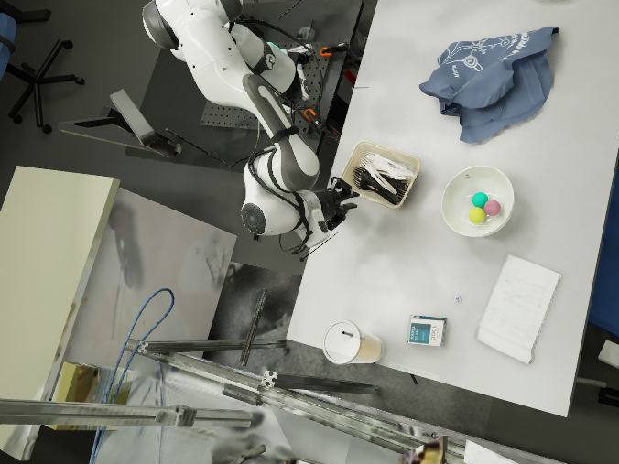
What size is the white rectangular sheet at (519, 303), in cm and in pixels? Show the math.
Actual span ≈ 21.8 cm
Endpoints: (502, 352), (535, 263)
Span in pixels = √((535 − 502)² + (352 − 263)²) = 95 px
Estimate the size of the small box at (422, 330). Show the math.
Actual span ≈ 9.4 cm
Endpoints: (408, 329), (445, 332)
Span in pixels = √((445 − 408)² + (332 − 329)²) = 37 px
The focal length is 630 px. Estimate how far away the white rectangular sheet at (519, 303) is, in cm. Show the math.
Distance = focal length × actual span / span in pixels = 630 × 21.8 / 95 = 144.6 cm
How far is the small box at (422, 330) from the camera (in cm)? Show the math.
Distance = focal length × actual span / span in pixels = 630 × 9.4 / 37 = 160.1 cm
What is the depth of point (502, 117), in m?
1.59
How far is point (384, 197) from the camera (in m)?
1.67
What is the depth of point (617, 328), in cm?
159.4
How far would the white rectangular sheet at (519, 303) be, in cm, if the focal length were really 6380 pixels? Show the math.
Distance = focal length × actual span / span in pixels = 6380 × 21.8 / 95 = 1464.0 cm
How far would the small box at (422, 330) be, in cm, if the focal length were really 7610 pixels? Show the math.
Distance = focal length × actual span / span in pixels = 7610 × 9.4 / 37 = 1933.4 cm
